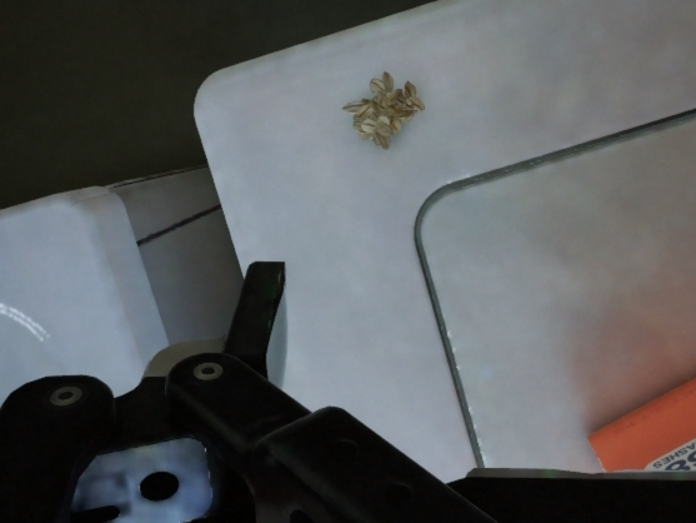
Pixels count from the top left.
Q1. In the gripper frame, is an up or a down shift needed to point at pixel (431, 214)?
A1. Down.

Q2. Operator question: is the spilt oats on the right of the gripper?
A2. No.

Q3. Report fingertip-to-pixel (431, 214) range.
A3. 0.217m.

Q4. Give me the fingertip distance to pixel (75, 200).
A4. 0.278m.

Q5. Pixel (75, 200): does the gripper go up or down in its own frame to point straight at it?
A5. Down.

